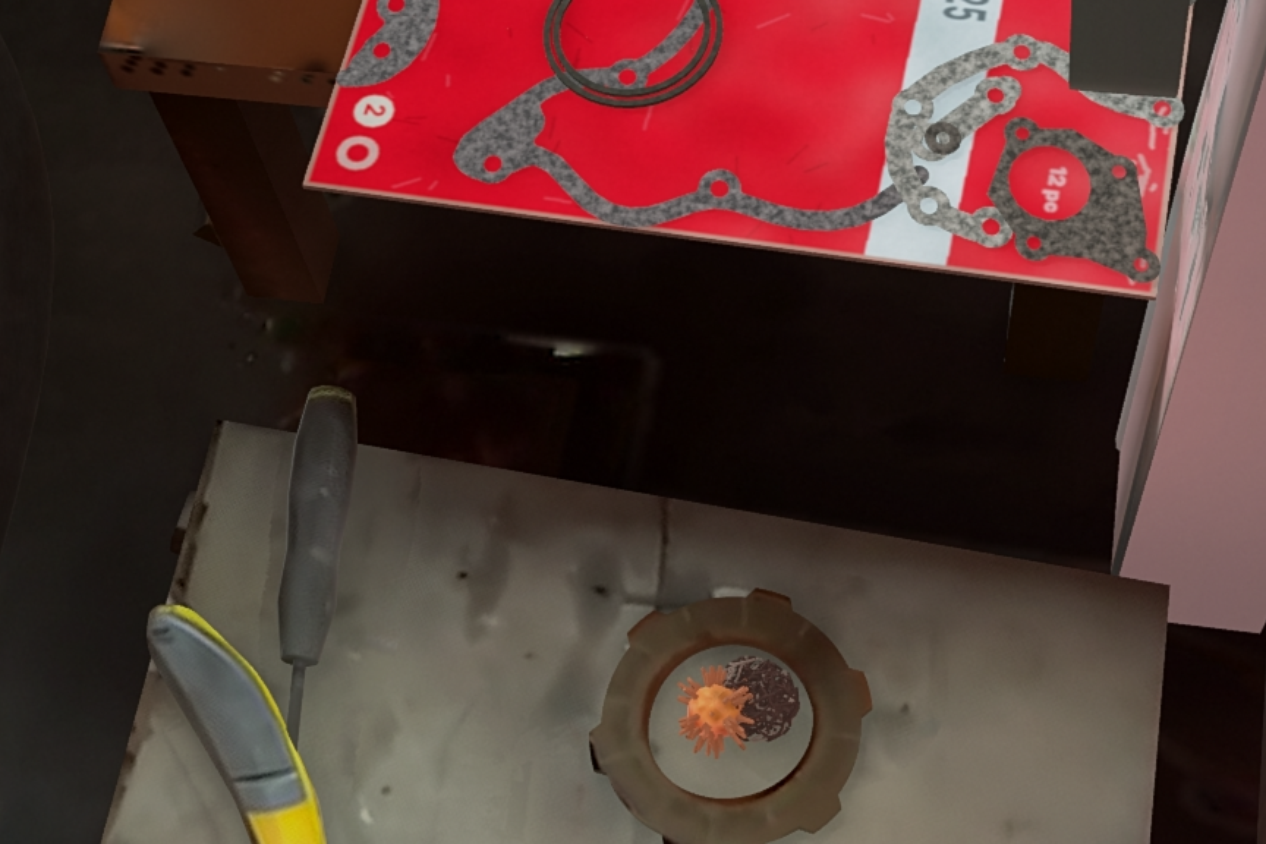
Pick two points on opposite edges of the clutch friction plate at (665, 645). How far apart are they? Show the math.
Actual span ~ 9.2 cm
Edge pixels: (609, 683), (855, 760)
Apparent span = sqrt((855 - 609)**2 + (760 - 683)**2) = 258 px
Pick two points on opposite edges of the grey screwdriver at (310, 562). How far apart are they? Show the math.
Actual span ~ 13.3 cm
Edge pixels: (289, 736), (333, 387)
Apparent span = sqrt((333 - 289)**2 + (736 - 387)**2) = 352 px
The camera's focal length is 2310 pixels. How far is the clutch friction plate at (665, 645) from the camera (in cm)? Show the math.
Depth = focal length * actual span / apparent span = 2310 * 9.2 / 258 = 82.4 cm
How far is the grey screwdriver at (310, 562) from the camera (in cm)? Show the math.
Depth = focal length * actual span / apparent span = 2310 * 13.3 / 352 = 87.3 cm
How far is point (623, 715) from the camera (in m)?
0.825
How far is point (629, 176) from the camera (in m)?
0.819
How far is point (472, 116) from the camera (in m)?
0.837
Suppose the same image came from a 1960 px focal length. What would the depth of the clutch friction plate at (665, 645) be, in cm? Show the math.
Depth = focal length * actual span / apparent span = 1960 * 9.2 / 258 = 69.9 cm
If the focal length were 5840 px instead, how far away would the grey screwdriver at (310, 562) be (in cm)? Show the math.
Depth = focal length * actual span / apparent span = 5840 * 13.3 / 352 = 220.7 cm
